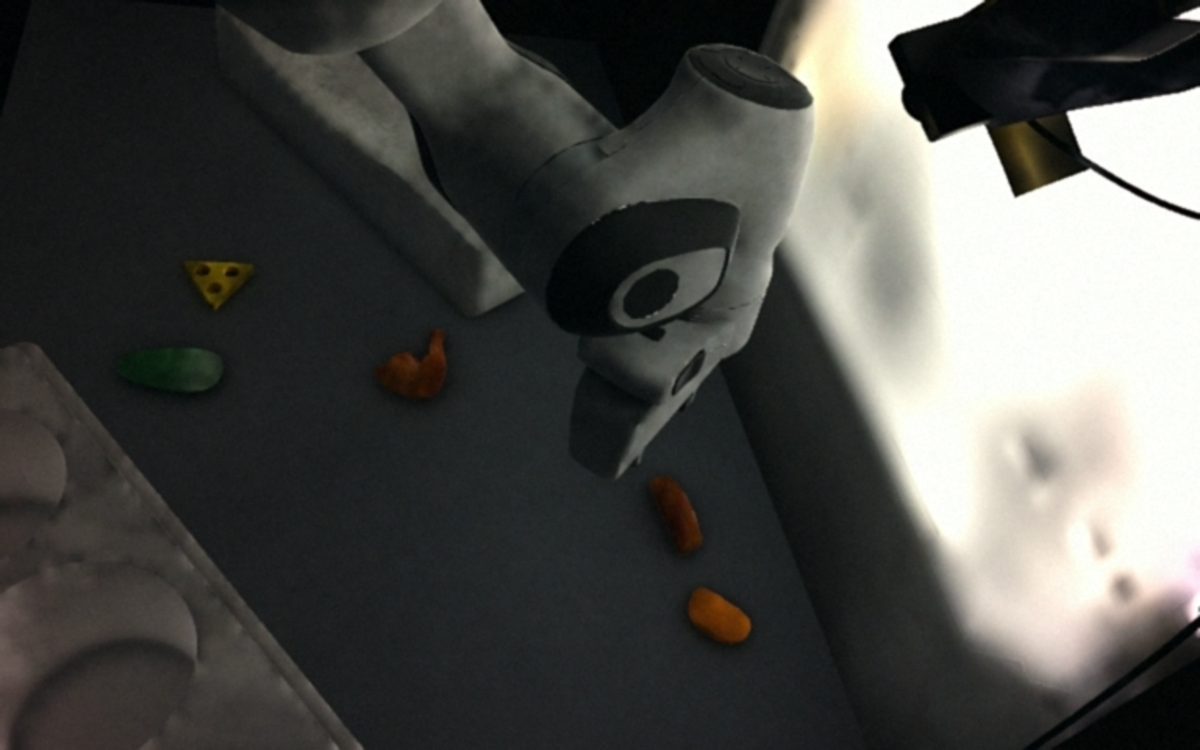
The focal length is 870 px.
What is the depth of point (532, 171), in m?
0.43
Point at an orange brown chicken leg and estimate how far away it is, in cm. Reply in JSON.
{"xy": [394, 372], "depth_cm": 67.6}
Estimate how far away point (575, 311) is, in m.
0.43
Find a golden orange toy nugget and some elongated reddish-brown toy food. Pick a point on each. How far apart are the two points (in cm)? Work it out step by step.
Golden orange toy nugget: pixel (730, 617), depth ≈ 62.2 cm
Elongated reddish-brown toy food: pixel (691, 539), depth ≈ 64.8 cm
Gap in the image plane ≈ 5.7 cm
Depth gap = 64.8 - 62.2 = 2.6 cm
Total distance = sqrt(gap in the image plane^2 + depth gap^2) = sqrt(5.7^2 + 2.6^2) = 6.3 cm
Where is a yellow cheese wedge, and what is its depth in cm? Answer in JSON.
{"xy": [227, 277], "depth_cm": 70.7}
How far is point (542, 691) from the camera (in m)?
0.57
